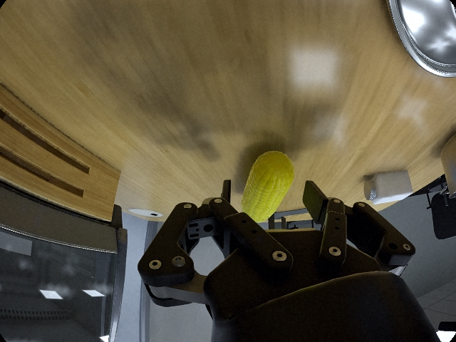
required vertical end effector shift to the spot at (153, 157), wrist frame = up 23mm
side offset from the fingertips to the spot at (153, 157) = left 108mm
TCP-closest the spot at (333, 184) or the spot at (312, 174) = the spot at (312, 174)
the spot at (153, 157) forward distance from tips along the tool axis = 15mm
